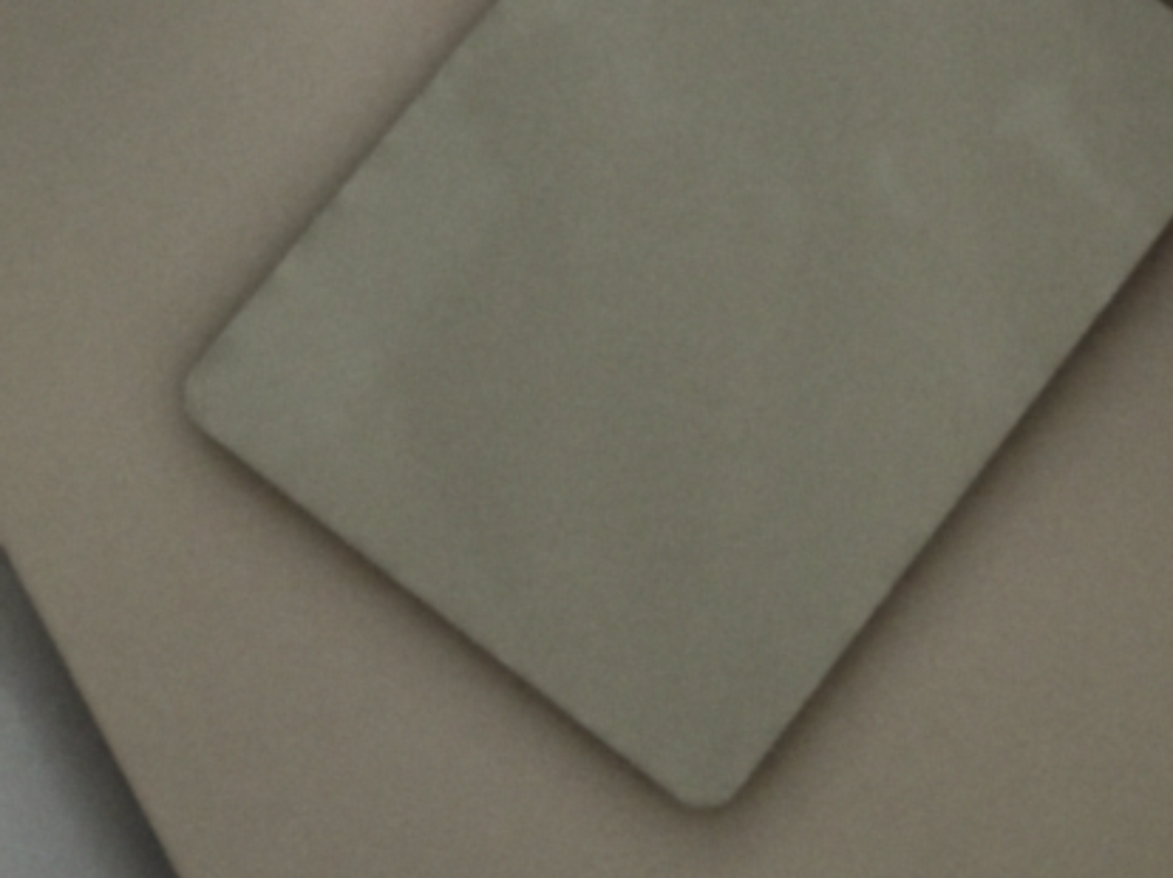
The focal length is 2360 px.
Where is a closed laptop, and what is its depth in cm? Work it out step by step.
Position in the image: (678, 352)
Opposite edges: (462, 44), (991, 455)
Apparent size = √((991 − 462)² + (455 − 44)²) = 670 px
Actual size ≈ 22.9 cm
Depth = focal length × actual size / apparent size = 2360 × 22.9 / 670 = 80.7 cm
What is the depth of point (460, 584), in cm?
78.4
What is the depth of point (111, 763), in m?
0.881
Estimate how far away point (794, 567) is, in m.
0.795
